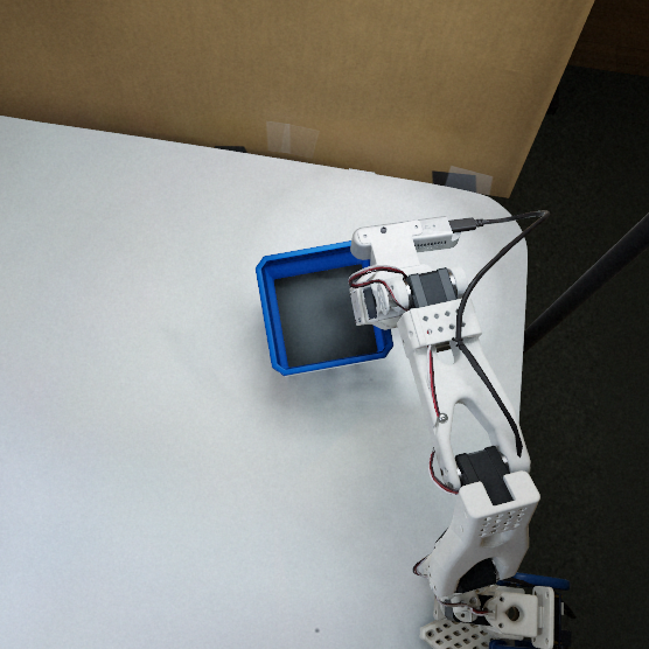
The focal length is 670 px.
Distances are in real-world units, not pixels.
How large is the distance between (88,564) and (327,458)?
0.812 feet

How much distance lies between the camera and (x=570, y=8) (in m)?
0.550

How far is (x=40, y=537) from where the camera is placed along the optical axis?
2.063ft

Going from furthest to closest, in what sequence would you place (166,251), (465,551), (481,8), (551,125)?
(551,125) → (166,251) → (481,8) → (465,551)

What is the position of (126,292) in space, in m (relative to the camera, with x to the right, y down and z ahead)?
(-0.210, -0.033, 0.719)

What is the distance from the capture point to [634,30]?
6.119 feet

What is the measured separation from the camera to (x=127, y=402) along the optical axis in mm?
679

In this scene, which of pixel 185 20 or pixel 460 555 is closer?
pixel 460 555

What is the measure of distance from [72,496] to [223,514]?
5.73 inches

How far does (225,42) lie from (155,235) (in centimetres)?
21.6

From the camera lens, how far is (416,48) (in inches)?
24.04

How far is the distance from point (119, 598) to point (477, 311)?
0.465 meters

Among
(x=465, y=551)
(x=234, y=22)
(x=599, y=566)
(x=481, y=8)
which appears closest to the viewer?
(x=465, y=551)

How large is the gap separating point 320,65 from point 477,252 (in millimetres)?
267

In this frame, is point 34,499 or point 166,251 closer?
point 34,499

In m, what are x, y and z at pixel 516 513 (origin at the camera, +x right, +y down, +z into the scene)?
(0.126, 0.123, 0.434)

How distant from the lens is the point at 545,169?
168.6 cm

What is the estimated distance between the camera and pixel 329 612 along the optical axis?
623 millimetres

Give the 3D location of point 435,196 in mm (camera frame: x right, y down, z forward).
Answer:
(129, -146, 786)

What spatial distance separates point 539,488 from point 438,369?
1.062 metres

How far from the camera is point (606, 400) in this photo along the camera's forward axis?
1.490 m

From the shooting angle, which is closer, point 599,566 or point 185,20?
point 185,20

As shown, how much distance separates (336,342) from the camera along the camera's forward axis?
668 mm
